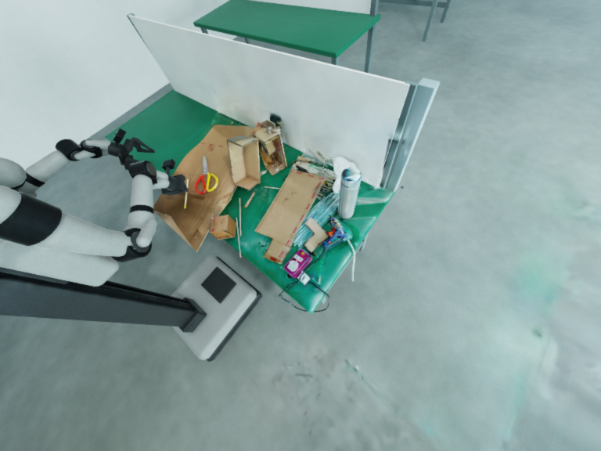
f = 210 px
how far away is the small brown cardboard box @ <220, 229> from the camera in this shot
0.852 metres
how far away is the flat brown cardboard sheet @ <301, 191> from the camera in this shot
0.930 metres
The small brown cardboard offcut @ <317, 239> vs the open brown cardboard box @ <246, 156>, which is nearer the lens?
the small brown cardboard offcut
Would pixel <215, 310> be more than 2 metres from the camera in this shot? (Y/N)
N
